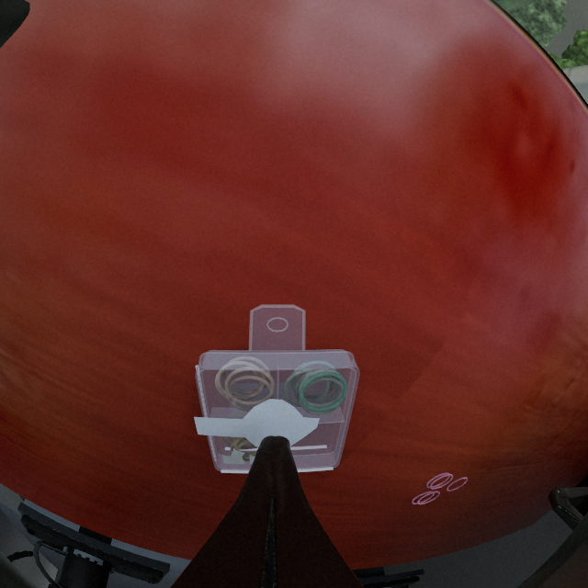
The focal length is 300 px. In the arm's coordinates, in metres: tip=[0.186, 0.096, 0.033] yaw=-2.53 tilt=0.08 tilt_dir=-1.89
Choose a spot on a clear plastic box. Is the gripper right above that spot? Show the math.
Clear plastic box: at (293, 411)
Going straight down, the gripper lands at: (272, 401)
Error right in the picture ≈ 0.010 m
Error up in the picture ≈ -0.005 m
Picture right, in the arm's axes = (cos(yaw), sin(yaw)) = (cos(-2.53), sin(-2.53)) = (-0.819, -0.574)
Picture up, in the arm's axes = (-sin(yaw), cos(yaw)) = (0.574, -0.819)
Move = error right · picture right + error up · picture up = 0.010 · (-0.819, -0.574) + (-0.005) · (0.574, -0.819) = (-0.011, -0.002) m
New position = tip + move = (0.186, 0.096) + (-0.011, -0.002) = (0.175, 0.094) m
Distance to move = √((-0.011)² + (-0.002)²) = 0.011 m
Lined up (within 0.02 m)? 0.011 < 0.02, so yes
